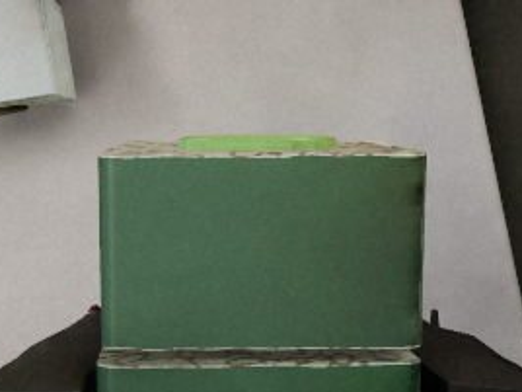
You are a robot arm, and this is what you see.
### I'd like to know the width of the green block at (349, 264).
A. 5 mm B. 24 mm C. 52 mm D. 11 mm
B. 24 mm

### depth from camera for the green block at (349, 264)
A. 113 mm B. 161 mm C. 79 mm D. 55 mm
A. 113 mm

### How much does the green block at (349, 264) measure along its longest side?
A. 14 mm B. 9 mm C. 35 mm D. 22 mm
C. 35 mm

